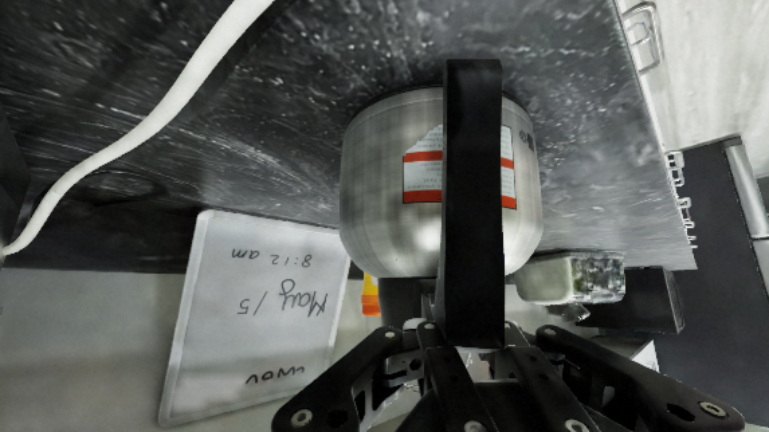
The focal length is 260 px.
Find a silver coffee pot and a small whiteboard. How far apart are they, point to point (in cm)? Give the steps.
Silver coffee pot: at (428, 154), depth ≈ 15.3 cm
Small whiteboard: at (273, 349), depth ≈ 50.7 cm
Gap in the image plane ≈ 38.1 cm
Depth gap = 50.7 − 15.3 = 35.4 cm
Distance = √(gap in the image plane² + depth gap²) = √(38.1² + 35.4²) = 52.0 cm
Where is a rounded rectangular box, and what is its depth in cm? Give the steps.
Position in the image: (592, 281)
Opposite edges: (569, 249), (569, 304)
Apparent size = 304 − 249 = 55 px
True size ≈ 17.2 cm
Depth = focal length × true size / apparent size = 260 × 17.2 / 55 = 81.3 cm
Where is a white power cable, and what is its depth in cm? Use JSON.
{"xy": [28, 235], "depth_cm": 25.3}
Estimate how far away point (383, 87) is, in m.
0.18
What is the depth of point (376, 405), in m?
0.10
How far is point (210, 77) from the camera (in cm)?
17.0
